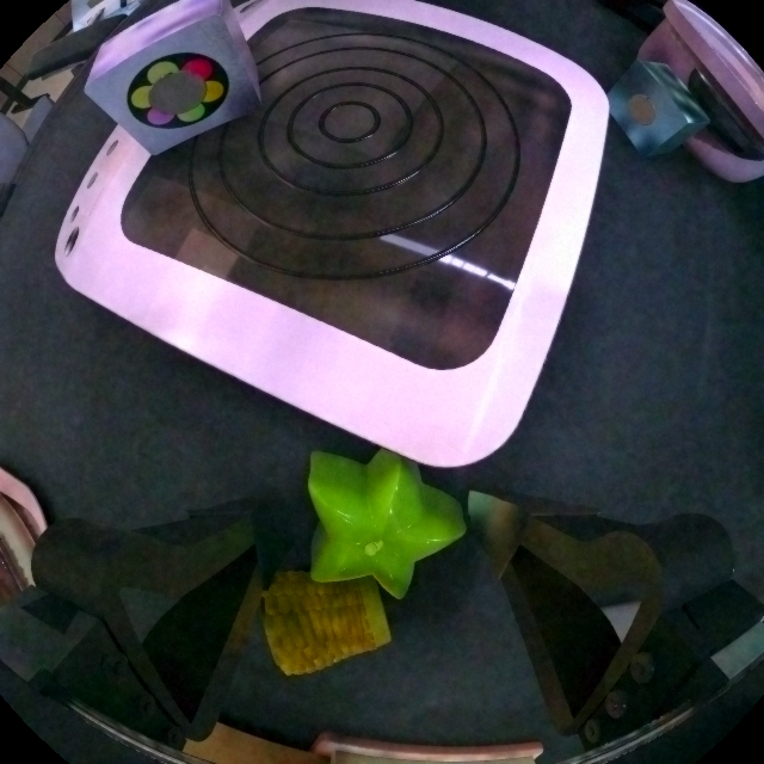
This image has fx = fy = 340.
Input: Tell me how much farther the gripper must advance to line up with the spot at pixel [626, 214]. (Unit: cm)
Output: 0.6 cm
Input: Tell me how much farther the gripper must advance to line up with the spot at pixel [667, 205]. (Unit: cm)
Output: 0.7 cm
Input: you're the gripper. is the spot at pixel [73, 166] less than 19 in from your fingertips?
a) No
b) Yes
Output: b)
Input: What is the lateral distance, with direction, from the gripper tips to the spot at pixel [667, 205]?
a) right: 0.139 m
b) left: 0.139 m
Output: a)
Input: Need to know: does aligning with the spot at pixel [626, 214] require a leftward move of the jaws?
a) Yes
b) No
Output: b)
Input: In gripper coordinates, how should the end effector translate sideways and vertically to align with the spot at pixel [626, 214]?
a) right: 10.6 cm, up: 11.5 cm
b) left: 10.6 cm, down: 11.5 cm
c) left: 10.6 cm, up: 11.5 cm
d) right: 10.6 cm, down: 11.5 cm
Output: a)
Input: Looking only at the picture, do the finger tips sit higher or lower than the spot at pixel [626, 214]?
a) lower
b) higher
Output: a)
